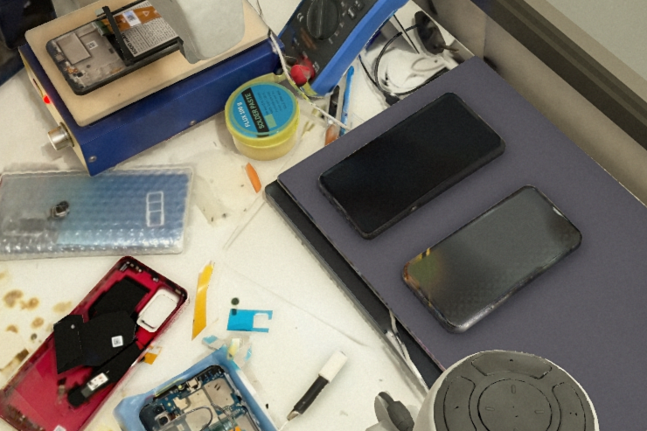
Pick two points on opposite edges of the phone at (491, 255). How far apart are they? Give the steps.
Actual span ≈ 7.4 cm
Edge pixels: (468, 222), (518, 292)
Span in the image = √((518 − 468)² + (292 − 222)²) = 86 px
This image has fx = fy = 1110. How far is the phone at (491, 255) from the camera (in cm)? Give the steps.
Depth = focal length × actual span ÷ span in the image = 1110 × 7.4 ÷ 86 = 95.5 cm
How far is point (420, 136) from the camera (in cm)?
98.7
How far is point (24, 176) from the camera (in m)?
1.003
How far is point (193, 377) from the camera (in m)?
0.872
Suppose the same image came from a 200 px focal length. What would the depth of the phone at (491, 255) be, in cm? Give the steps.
Depth = focal length × actual span ÷ span in the image = 200 × 7.4 ÷ 86 = 17.2 cm
